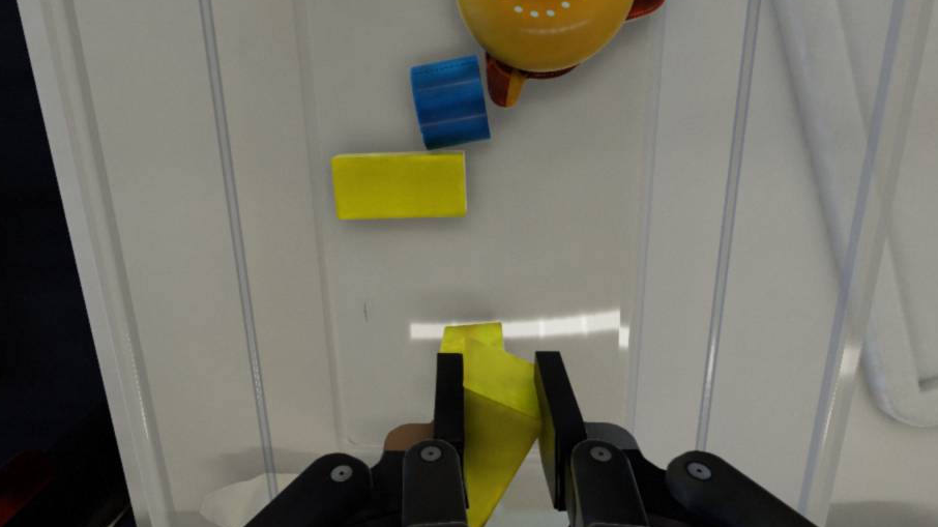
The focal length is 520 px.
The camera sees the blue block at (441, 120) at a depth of 22.2 centimetres.
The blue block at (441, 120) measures 3.0 centimetres across.
